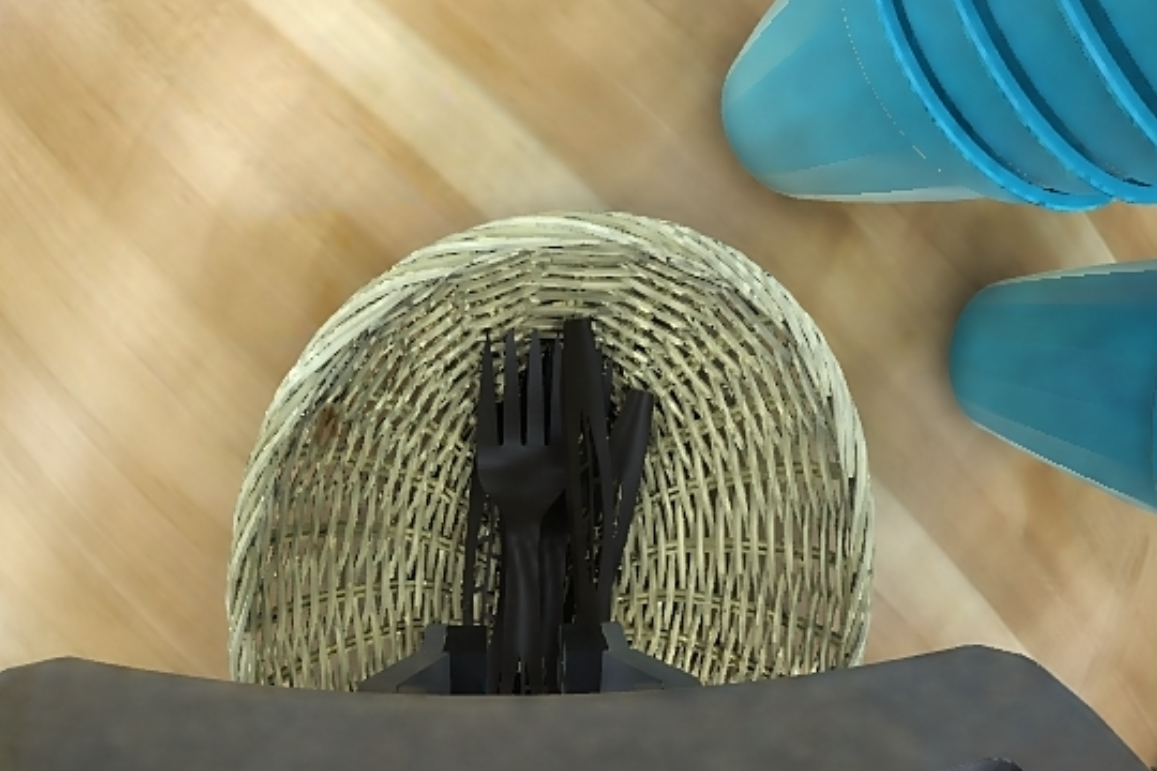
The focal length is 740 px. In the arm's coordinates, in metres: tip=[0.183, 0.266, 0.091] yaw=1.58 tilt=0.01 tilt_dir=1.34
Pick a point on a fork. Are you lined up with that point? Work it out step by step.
Fork: pixel (519, 465)
Going straight down, the gripper lands at: (519, 613)
Offset right in the picture ≈ 0.000 m
Offset up in the picture ≈ 0.039 m
Picture right, in the arm's axes = (cos(yaw), sin(yaw)) = (cos(1.58), sin(1.58)) = (-0.009, 1.000)
Picture up, in the arm's axes = (-sin(yaw), cos(yaw)) = (-1.000, -0.009)
Move = offset right · picture right + offset up · picture up = 0.000 · (-0.009, 1.000) + 0.039 · (-1.000, -0.009) = (-0.039, 0.000) m
New position = tip + move = (0.183, 0.266) + (-0.039, 0.000) = (0.144, 0.266) m
Length of the move = √((-0.039)² + 0.000²) = 0.039 m
Lined up (within 0.02 m)? 0.039 ≥ 0.02, so no
